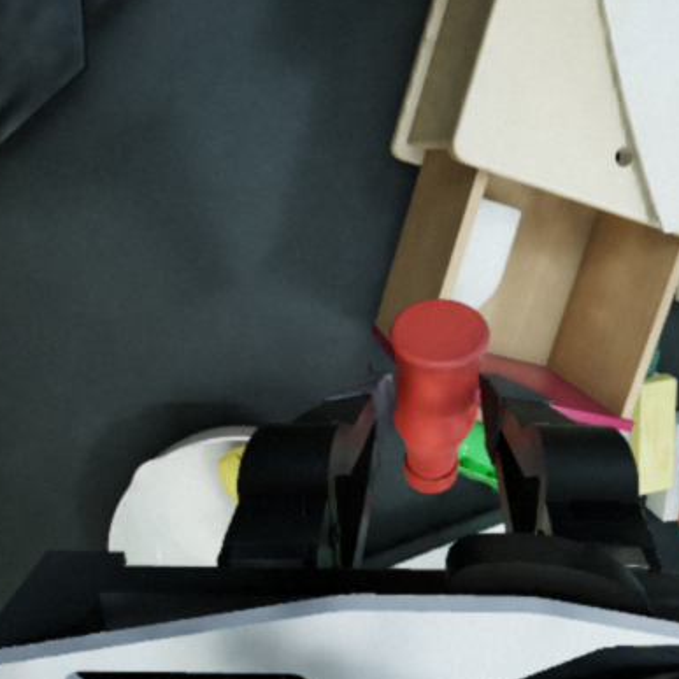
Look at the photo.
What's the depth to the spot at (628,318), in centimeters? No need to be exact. ~31 cm
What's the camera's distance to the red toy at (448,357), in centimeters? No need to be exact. ~19 cm
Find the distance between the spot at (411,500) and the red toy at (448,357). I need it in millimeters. ~238 mm
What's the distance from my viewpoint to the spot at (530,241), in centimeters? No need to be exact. ~35 cm
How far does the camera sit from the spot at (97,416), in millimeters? ~361 mm
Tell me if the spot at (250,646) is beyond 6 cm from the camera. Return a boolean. True
